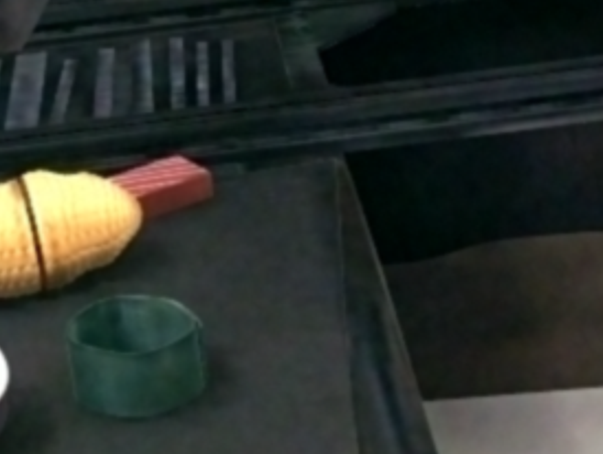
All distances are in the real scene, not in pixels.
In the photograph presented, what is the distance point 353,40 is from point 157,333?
1.288 ft

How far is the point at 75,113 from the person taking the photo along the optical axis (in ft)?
3.04

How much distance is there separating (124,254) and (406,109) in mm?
135

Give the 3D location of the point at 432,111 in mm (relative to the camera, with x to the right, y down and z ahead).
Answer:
(51, -45, 861)

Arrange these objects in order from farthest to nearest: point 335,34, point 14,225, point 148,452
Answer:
point 335,34, point 14,225, point 148,452

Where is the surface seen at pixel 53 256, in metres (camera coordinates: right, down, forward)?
(-0.083, 0.010, 0.744)

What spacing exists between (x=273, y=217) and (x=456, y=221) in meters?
0.33

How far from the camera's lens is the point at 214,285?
75.3 centimetres

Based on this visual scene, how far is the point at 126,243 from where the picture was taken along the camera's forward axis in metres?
0.76

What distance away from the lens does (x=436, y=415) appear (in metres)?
0.96

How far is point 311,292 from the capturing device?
74.0 centimetres

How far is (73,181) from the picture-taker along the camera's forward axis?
29.71 inches

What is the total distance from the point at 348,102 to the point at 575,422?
0.609 feet

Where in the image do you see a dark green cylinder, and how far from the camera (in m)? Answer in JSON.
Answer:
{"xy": [130, 366], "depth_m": 0.662}

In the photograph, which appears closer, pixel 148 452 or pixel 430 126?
pixel 148 452

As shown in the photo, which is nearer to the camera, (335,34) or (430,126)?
(430,126)

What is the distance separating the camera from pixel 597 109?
860 mm

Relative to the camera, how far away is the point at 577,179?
1120 millimetres
